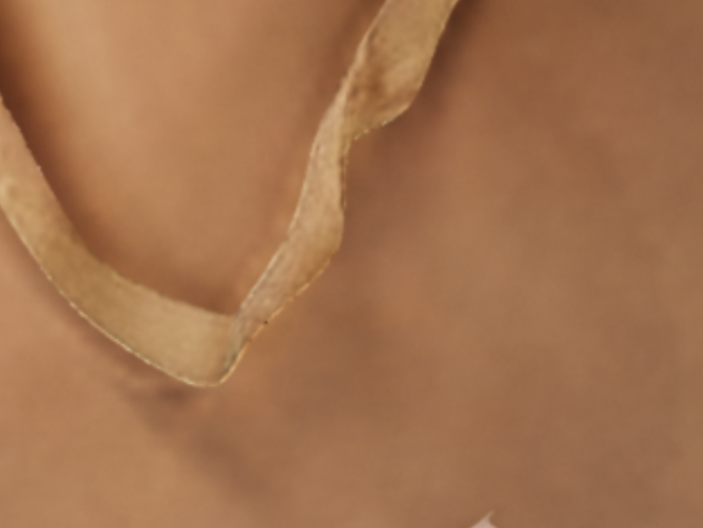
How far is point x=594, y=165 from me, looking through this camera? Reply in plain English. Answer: It's 31.2 centimetres away.
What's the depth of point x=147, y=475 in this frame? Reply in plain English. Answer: Roughly 32.0 centimetres.
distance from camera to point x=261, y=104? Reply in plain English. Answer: About 28.2 centimetres from the camera.
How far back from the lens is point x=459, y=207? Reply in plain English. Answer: 30.5 centimetres.
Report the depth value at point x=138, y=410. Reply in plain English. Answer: Approximately 31.2 centimetres.
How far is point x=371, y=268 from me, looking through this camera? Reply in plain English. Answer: Somewhere near 30.5 centimetres.
